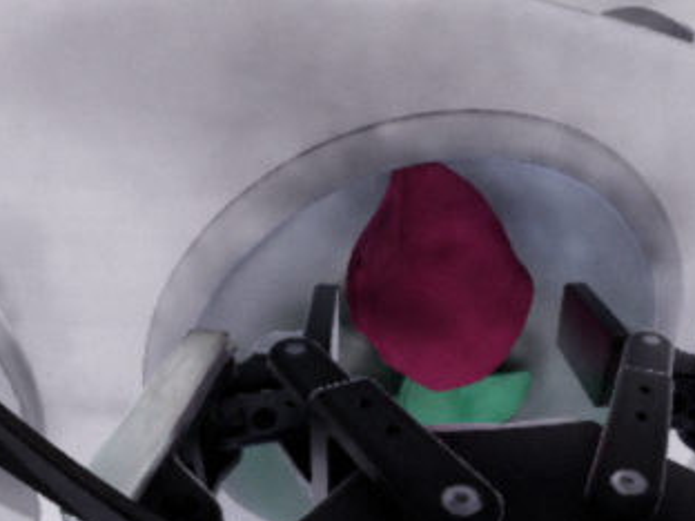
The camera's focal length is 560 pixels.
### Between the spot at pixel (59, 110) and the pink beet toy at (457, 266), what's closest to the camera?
the spot at pixel (59, 110)

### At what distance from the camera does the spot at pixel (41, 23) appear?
roughly 96 mm

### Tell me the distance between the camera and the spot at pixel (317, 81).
roughly 111 mm

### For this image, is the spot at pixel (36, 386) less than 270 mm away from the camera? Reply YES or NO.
YES

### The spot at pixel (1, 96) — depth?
roughly 102 mm

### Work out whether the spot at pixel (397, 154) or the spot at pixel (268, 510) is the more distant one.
the spot at pixel (268, 510)

